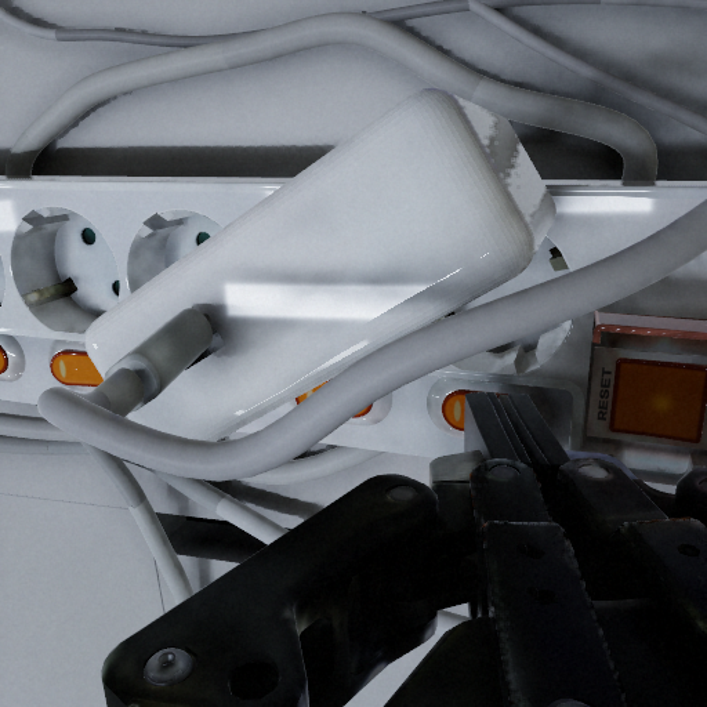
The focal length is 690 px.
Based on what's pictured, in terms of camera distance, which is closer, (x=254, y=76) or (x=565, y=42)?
(x=565, y=42)

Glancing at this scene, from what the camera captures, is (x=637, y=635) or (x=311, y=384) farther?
(x=311, y=384)

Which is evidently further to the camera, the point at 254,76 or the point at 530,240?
the point at 254,76

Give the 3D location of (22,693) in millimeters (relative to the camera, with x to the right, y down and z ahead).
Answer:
(-169, 174, 355)

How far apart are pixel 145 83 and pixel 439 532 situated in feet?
0.590

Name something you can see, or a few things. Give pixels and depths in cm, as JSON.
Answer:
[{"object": "small usb plug", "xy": [187, 327], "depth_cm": 9.9}, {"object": "power cord", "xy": [198, 62], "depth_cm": 21.5}, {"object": "cable", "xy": [608, 279], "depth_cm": 5.4}]

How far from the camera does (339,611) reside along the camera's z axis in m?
0.100

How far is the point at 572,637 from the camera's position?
2.99 inches

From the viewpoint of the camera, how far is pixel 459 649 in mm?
84

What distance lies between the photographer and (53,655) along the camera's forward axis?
0.338 meters

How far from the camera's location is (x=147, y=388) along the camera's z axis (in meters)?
0.091

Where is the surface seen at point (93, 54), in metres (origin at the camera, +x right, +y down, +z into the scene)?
(-0.089, -0.102, 0.236)

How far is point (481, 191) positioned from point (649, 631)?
0.059 meters

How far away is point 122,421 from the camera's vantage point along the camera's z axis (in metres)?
0.065

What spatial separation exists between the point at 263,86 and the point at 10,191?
0.083 metres

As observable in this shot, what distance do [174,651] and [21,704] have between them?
34.8cm

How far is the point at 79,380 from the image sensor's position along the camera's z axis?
8.59 inches

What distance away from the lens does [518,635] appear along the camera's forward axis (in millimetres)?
76
